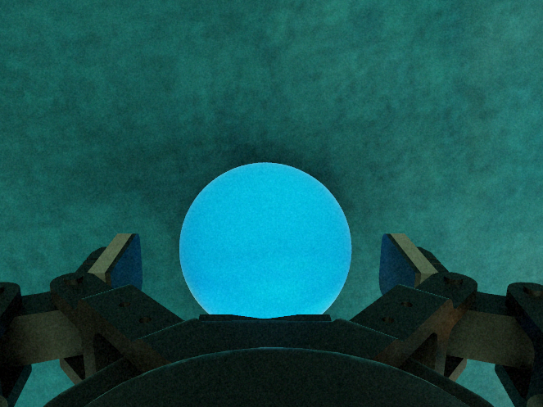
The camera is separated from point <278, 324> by 4.4 inches.
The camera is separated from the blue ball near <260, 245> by 6.0 inches.
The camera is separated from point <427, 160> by 8.2 inches.
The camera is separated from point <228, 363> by 2.1 inches.
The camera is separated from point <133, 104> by 7.8 inches.
